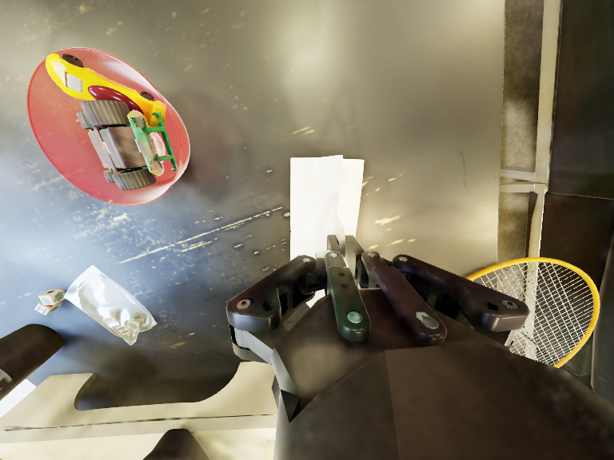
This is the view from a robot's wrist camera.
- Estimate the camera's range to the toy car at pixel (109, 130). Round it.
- 15cm.
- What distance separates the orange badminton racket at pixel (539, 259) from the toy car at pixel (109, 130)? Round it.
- 49cm.
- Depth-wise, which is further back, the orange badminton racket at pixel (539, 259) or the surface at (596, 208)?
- The surface at (596, 208).
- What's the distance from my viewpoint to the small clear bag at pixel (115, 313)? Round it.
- 27cm.
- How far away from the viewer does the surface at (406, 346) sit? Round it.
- 6cm.
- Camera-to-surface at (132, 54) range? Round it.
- 18cm.
